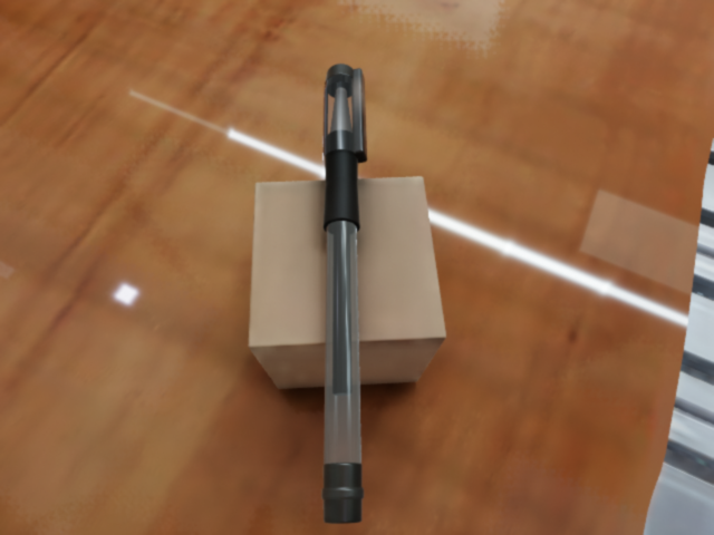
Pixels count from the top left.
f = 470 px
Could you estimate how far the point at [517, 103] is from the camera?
26.3 cm.
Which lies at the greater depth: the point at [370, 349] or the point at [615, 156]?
The point at [615, 156].
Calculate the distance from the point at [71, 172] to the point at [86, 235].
4.0 cm.
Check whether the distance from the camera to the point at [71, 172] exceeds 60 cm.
No.
